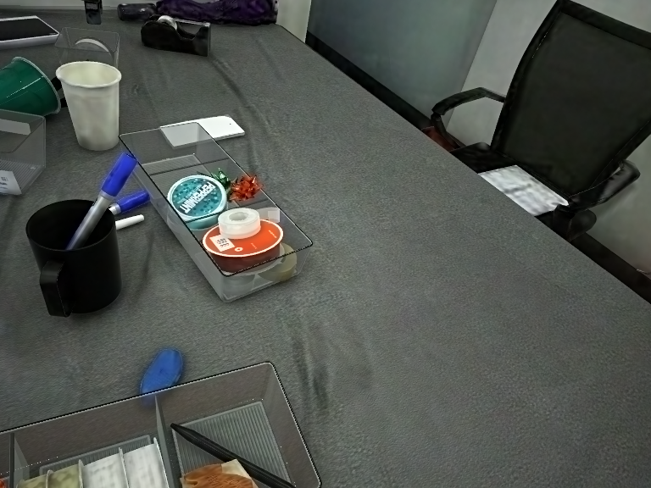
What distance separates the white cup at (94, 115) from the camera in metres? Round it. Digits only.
0.72
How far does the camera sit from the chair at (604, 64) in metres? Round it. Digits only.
1.36
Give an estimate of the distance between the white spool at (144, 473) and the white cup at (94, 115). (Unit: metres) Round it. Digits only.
0.56
